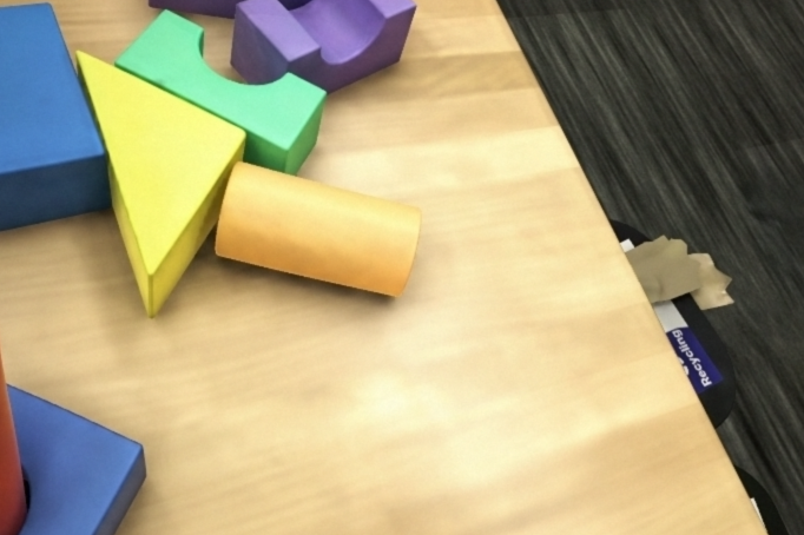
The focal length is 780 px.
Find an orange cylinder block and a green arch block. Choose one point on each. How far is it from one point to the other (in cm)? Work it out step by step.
Orange cylinder block: pixel (291, 206), depth ~ 29.7 cm
Green arch block: pixel (165, 64), depth ~ 31.0 cm
Difference in the image plane ~ 7.8 cm
Depth difference = 31.0 - 29.7 = 1.3 cm
Distance = sqrt(difference in the image plane**2 + depth difference**2) = sqrt(7.8**2 + 1.3**2) = 7.9 cm
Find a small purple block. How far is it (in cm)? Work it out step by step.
Position in the image: (341, 26)
Edges: (233, 67), (412, 0)
Size in the image = sqrt((412 - 233)**2 + (67 - 0)**2) = 191 px
True size ~ 8.9 cm
Depth = focal length * true size / size in the image = 780 * 8.9 / 191 = 36.3 cm
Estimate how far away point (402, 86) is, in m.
0.395
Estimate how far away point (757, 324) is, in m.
1.694
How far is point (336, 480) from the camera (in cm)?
29.2
